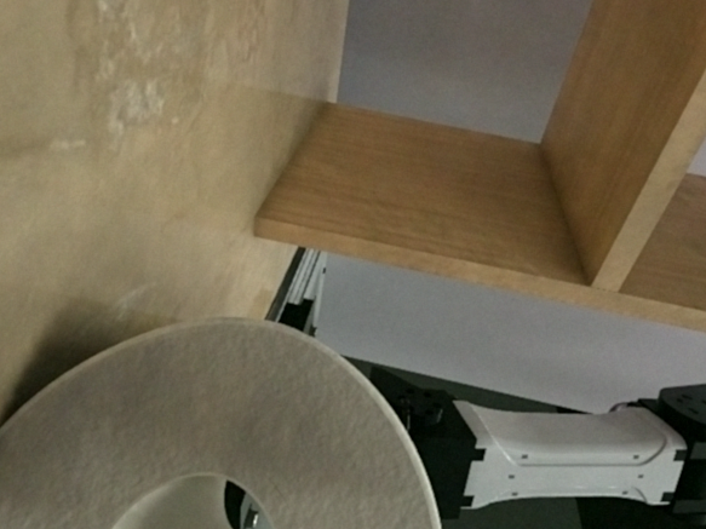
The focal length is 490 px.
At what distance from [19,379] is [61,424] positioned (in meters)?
0.016

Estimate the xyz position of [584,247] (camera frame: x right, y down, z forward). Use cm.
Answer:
(14.3, -1.3, 30.1)

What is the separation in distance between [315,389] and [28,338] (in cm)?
6.9

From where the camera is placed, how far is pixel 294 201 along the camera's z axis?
31.0 centimetres

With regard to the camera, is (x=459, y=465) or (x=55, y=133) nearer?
(x=55, y=133)

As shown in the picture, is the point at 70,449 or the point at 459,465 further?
the point at 459,465

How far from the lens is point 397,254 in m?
0.292

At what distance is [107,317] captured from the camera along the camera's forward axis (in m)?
0.156

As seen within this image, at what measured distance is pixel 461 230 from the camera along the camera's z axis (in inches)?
12.18

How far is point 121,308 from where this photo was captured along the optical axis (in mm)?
164

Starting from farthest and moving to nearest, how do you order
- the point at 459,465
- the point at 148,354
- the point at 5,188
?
the point at 459,465, the point at 148,354, the point at 5,188

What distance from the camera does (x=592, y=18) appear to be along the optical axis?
1.140 feet

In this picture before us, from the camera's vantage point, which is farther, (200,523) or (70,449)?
(200,523)

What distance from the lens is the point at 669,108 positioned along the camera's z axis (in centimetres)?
22.6

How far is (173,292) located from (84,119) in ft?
0.314

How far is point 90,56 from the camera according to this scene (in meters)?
0.114

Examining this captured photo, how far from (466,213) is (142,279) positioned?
0.711ft

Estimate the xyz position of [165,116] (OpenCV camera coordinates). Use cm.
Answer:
(-6.1, -4.9, 15.7)

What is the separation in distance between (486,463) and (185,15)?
35.4 centimetres

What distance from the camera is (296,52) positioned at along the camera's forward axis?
298 millimetres

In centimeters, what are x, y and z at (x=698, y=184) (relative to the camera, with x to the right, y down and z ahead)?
(29.6, -7.1, 41.0)

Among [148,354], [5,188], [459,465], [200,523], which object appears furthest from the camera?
[459,465]

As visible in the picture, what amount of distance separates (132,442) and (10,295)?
0.139ft
